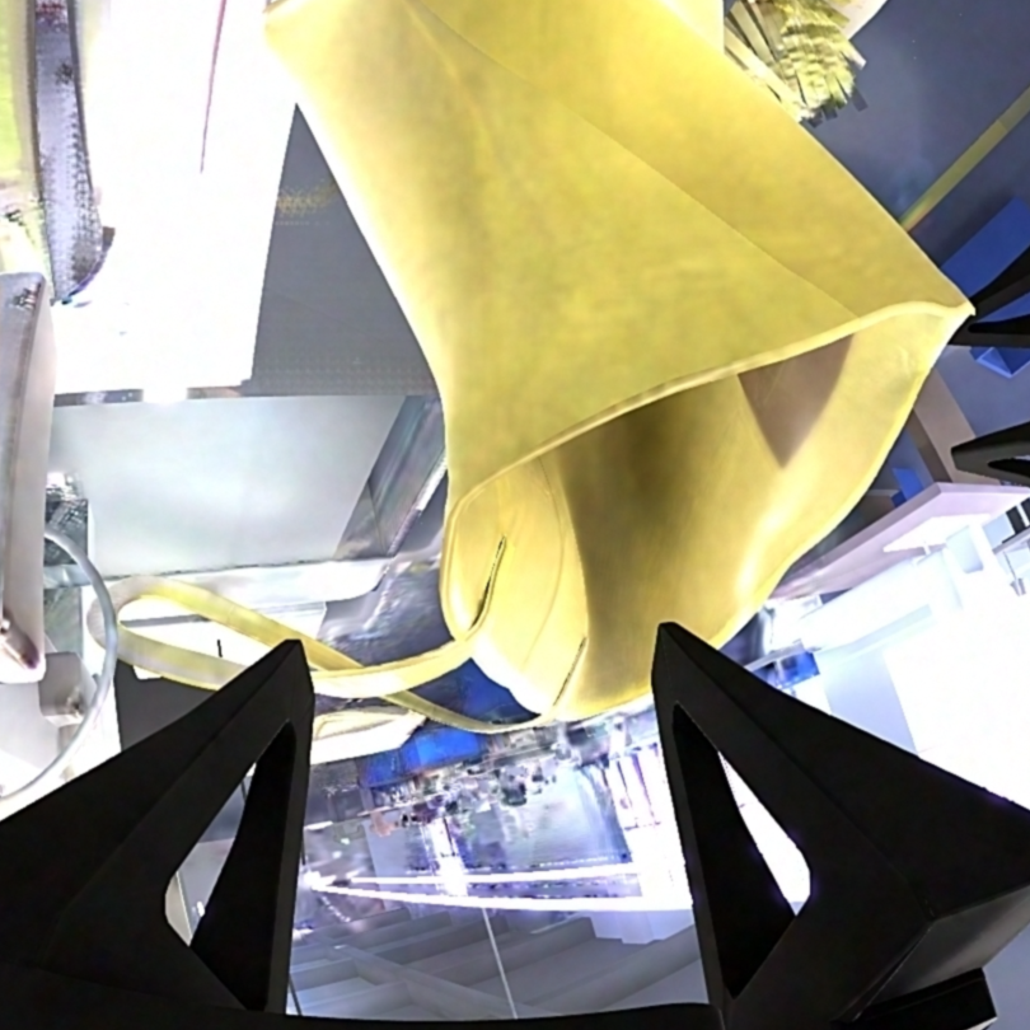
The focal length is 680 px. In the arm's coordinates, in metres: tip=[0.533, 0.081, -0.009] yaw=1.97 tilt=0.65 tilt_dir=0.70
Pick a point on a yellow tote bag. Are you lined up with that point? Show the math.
Yellow tote bag: at (478, 74)
Spot straight below the gripper: (447, 533)
Offset right in the image ≈ 0.025 m
Offset up in the image ≈ 0.052 m
Image right, in the arm's axes = (cos(yaw), sin(yaw)) = (cos(1.97), sin(1.97)) = (-0.389, 0.921)
Image up, in the arm's axes = (-sin(yaw), cos(yaw)) = (-0.921, -0.389)
Move = offset right * image right + offset up * image up = 0.025 * (-0.389, 0.921) + 0.052 * (-0.921, -0.389) = (-0.058, 0.003) m
Target = tip + move = (0.533, 0.081) + (-0.058, 0.003) = (0.475, 0.084) m
Length of the move = sqrt((-0.058)^2 + 0.003^2) = 0.058 m
Lined up (within 0.02 m)? 0.058 >= 0.02, so no
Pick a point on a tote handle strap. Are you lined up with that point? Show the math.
Tote handle strap: at (169, 656)
Spot straight below the gripper: (447, 533)
Offset right in the image ≈ -0.112 m
Offset up in the image ≈ -0.117 m
Image right, in the arm's axes = (cos(yaw), sin(yaw)) = (cos(1.97), sin(1.97)) = (-0.389, 0.921)
Image up, in the arm's axes = (-sin(yaw), cos(yaw)) = (-0.921, -0.389)
Move = offset right * image right + offset up * image up = -0.112 * (-0.389, 0.921) + (-0.117) * (-0.921, -0.389) = (0.151, -0.058) m
Target = tip + move = (0.533, 0.081) + (0.151, -0.058) = (0.684, 0.023) m
Length of the move = sqrt(0.151^2 + (-0.058)^2) = 0.162 m
Lined up (within 0.02 m)? 0.162 >= 0.02, so no
